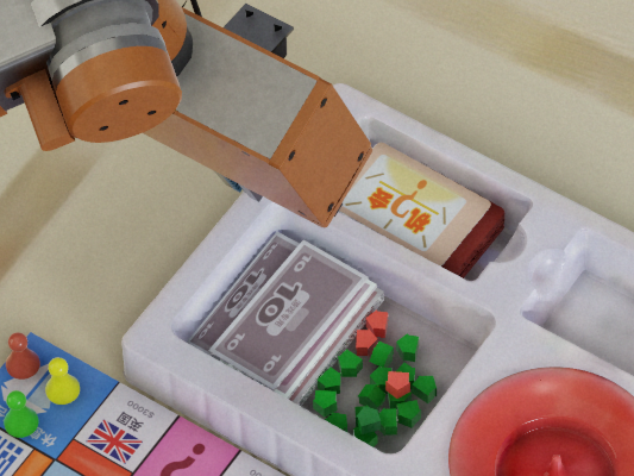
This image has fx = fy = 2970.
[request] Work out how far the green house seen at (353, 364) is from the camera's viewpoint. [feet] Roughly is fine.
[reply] approximately 5 feet
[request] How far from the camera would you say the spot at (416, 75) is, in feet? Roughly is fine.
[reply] approximately 5 feet
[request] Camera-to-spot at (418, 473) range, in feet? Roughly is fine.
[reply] approximately 5 feet
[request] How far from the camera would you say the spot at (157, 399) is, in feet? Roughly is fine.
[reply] approximately 5 feet
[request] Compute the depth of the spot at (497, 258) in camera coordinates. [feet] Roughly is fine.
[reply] approximately 5 feet
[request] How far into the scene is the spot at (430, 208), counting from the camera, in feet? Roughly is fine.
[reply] approximately 5 feet
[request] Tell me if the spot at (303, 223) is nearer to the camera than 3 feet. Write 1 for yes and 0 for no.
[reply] 0
